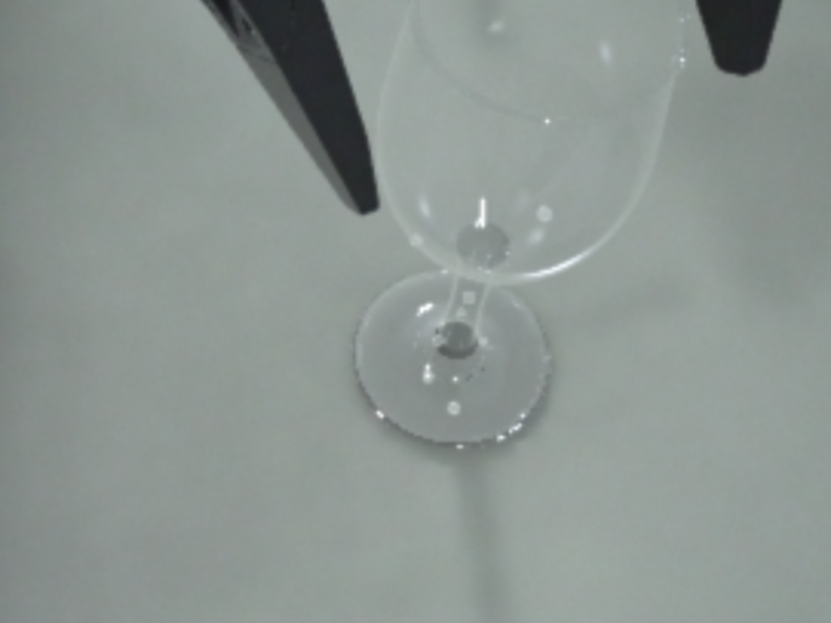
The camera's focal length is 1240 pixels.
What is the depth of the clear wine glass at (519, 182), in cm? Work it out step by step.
True size ≈ 5.2 cm
Edges: (377, 139), (628, 215)
Apparent size = √((628 - 377)² + (215 - 139)²) = 262 px
Depth = focal length × true size / apparent size = 1240 × 5.2 / 262 = 24.6 cm
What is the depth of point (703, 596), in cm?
32.1
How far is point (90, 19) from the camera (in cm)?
39.3
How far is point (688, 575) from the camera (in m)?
0.323
